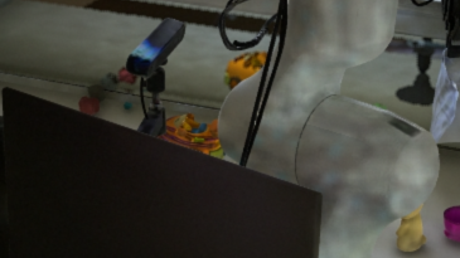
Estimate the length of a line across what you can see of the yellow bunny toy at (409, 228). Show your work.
Physical span ≈ 3.7 cm
Edge pixels: (397, 229), (422, 227)
Span in the image = √((422 - 397)² + (229 - 227)²) = 25 px
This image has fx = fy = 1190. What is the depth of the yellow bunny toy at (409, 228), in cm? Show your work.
Depth = focal length × physical span / span in the image = 1190 × 3.7 / 25 = 176.1 cm
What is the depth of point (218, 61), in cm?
209.8
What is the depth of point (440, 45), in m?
1.954
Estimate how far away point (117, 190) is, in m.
1.012
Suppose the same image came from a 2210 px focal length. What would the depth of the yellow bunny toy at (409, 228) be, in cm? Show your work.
Depth = focal length × physical span / span in the image = 2210 × 3.7 / 25 = 327.1 cm
